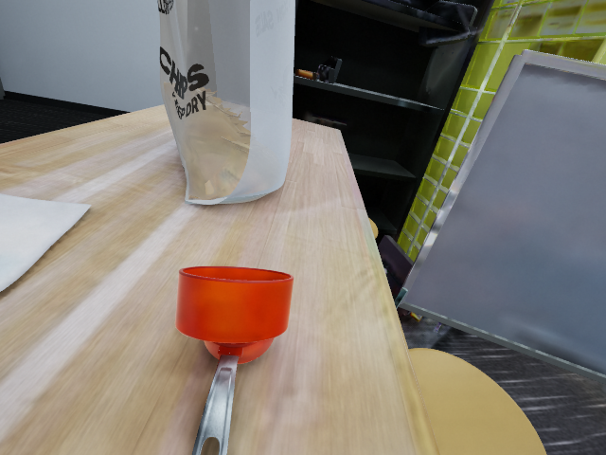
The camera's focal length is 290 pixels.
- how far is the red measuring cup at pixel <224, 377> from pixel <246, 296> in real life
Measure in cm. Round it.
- The real-world distance between pixel <246, 296> and the red measuring cup at pixel <224, 377> is approximately 7 cm.
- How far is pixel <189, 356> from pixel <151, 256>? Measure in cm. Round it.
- Going straight from pixel <189, 356> to pixel <151, 256> covers 13 cm.
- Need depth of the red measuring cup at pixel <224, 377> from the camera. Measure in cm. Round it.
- The distance between the lens and the red measuring cup at pixel <224, 377> is 19 cm.
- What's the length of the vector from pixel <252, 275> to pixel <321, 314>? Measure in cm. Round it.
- Between pixel <252, 275> and pixel <321, 314>, the distance is 9 cm.
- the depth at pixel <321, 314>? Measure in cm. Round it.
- Pixel <321, 314> has a depth from the camera of 29 cm.
